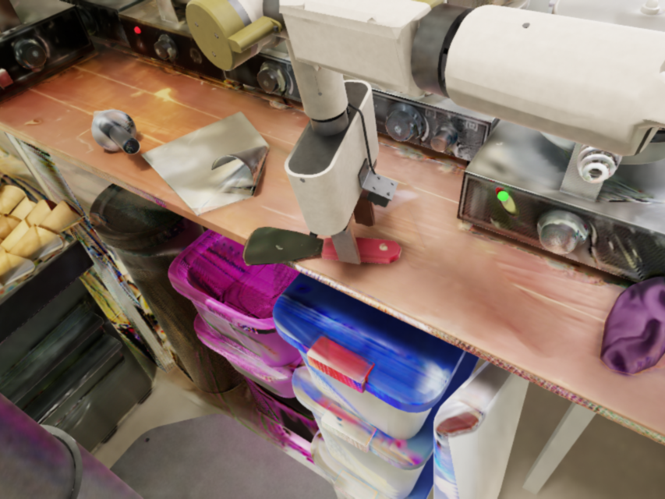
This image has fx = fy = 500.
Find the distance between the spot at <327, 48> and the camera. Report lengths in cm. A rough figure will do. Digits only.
32
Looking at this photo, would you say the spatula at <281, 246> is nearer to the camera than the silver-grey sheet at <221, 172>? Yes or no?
yes
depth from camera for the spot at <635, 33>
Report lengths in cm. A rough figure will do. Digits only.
20
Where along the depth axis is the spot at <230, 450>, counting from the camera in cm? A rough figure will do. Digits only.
113
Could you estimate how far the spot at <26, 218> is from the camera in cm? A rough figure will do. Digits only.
105
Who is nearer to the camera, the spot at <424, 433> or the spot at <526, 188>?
spot at <526, 188>
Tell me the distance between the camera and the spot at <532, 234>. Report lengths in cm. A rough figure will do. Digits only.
59
